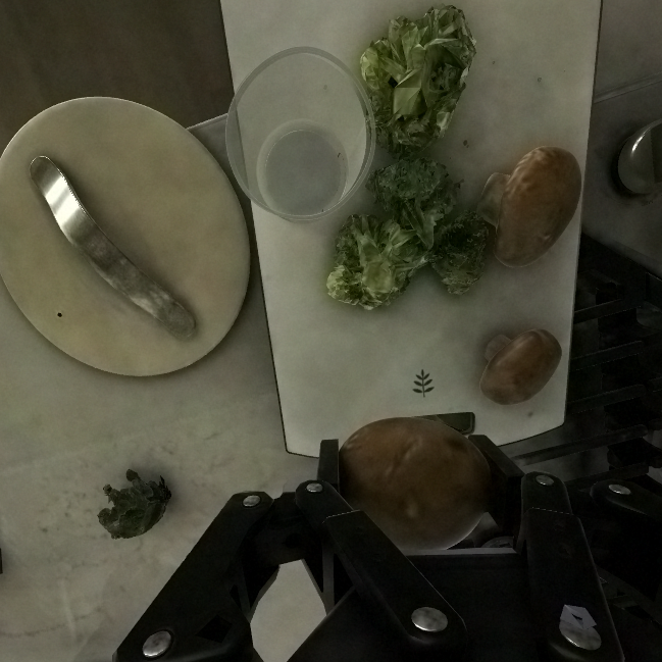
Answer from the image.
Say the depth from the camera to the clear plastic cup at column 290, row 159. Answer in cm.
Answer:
26.0 cm
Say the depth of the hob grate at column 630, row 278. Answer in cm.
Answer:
28.5 cm
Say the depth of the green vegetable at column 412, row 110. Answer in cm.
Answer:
23.0 cm
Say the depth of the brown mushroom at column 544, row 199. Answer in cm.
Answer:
21.8 cm
